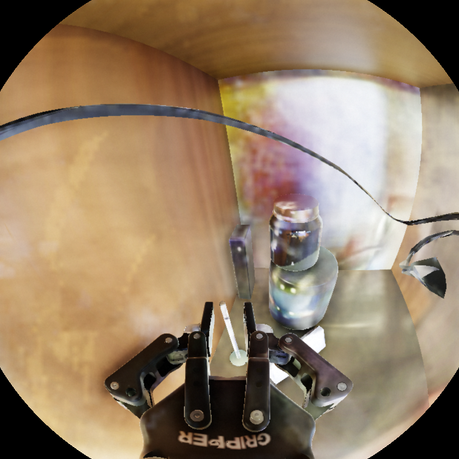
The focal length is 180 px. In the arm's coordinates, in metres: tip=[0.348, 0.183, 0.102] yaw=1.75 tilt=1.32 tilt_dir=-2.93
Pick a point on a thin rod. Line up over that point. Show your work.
Thin rod: at (237, 354)
Spot straight below the gripper: (241, 357)
Error right in the picture ≈ -0.003 m
Error up in the picture ≈ -0.002 m
Picture right, in the arm's axes = (cos(yaw), sin(yaw)) = (cos(1.75), sin(1.75)) = (-0.178, 0.984)
Picture up, in the arm's axes = (-sin(yaw), cos(yaw)) = (-0.984, -0.178)
Move = error right · picture right + error up · picture up = -0.003 · (-0.178, 0.984) + (-0.002) · (-0.984, -0.178) = (0.003, -0.003) m
New position = tip + move = (0.348, 0.183) + (0.003, -0.003) = (0.351, 0.180) m
Distance to move = √(0.003² + (-0.003)²) = 0.004 m
Lined up already (within 0.02 m)? 0.004 < 0.02, so yes
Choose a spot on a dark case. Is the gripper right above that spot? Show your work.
Dark case: at (239, 260)
Spot straight below the gripper: (241, 357)
Error right in the picture ≈ 0.012 m
Error up in the picture ≈ 0.109 m
Picture right, in the arm's axes = (cos(yaw), sin(yaw)) = (cos(1.75), sin(1.75)) = (-0.178, 0.984)
Picture up, in the arm's axes = (-sin(yaw), cos(yaw)) = (-0.984, -0.178)
Move = error right · picture right + error up · picture up = 0.012 · (-0.178, 0.984) + 0.109 · (-0.984, -0.178) = (-0.109, -0.008) m
New position = tip + move = (0.348, 0.183) + (-0.109, -0.008) = (0.239, 0.175) m
Distance to move = √((-0.109)² + (-0.008)²) = 0.109 m
Lined up (within 0.02 m)? 0.109 ≥ 0.02, so no
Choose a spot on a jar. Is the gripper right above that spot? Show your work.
Jar: at (291, 221)
Spot straight below the gripper: (241, 357)
Error right in the picture ≈ 0.073 m
Error up in the picture ≈ 0.064 m
Picture right, in the arm's axes = (cos(yaw), sin(yaw)) = (cos(1.75), sin(1.75)) = (-0.178, 0.984)
Picture up, in the arm's axes = (-sin(yaw), cos(yaw)) = (-0.984, -0.178)
Move = error right · picture right + error up · picture up = 0.073 · (-0.178, 0.984) + 0.064 · (-0.984, -0.178) = (-0.076, 0.060) m
New position = tip + move = (0.348, 0.183) + (-0.076, 0.060) = (0.272, 0.243) m
Distance to move = √((-0.076)² + 0.060²) = 0.097 m
Lined up (within 0.02 m)? 0.097 ≥ 0.02, so no
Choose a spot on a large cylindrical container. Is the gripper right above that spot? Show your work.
Large cylindrical container: at (302, 295)
Spot straight below the gripper: (241, 357)
Error right in the picture ≈ 0.080 m
Error up in the picture ≈ 0.031 m
Picture right, in the arm's axes = (cos(yaw), sin(yaw)) = (cos(1.75), sin(1.75)) = (-0.178, 0.984)
Picture up, in the arm's axes = (-sin(yaw), cos(yaw)) = (-0.984, -0.178)
Move = error right · picture right + error up · picture up = 0.080 · (-0.178, 0.984) + 0.031 · (-0.984, -0.178) = (-0.045, 0.073) m
New position = tip + move = (0.348, 0.183) + (-0.045, 0.073) = (0.303, 0.256) m
Distance to move = √((-0.045)² + 0.073²) = 0.086 m
Lined up (within 0.02 m)? 0.086 ≥ 0.02, so no
